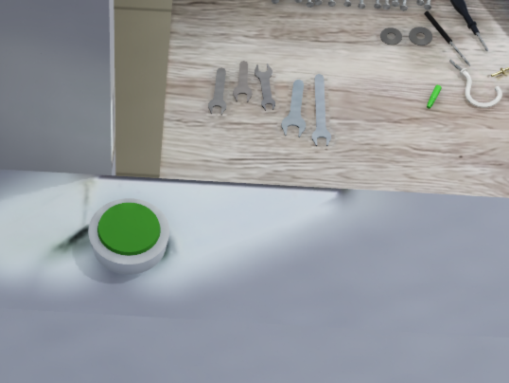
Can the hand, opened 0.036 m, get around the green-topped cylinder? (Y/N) N
